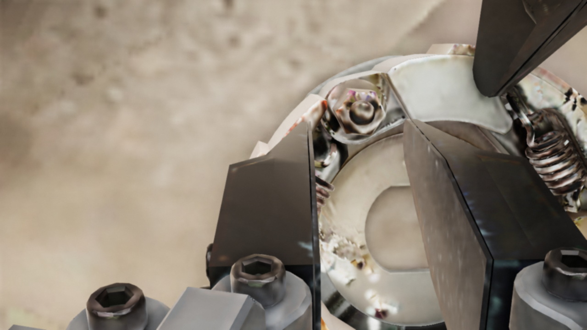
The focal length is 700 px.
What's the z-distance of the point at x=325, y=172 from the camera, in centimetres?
Looks like 17.1 centimetres.
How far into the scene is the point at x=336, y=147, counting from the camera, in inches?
6.5 inches, roughly.
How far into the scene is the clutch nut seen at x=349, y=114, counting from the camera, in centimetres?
Its depth is about 15.6 centimetres.
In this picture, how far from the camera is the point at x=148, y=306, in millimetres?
Maybe 66 millimetres.
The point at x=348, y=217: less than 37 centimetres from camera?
Yes
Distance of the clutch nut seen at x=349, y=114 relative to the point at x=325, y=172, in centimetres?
It's about 2.0 centimetres.
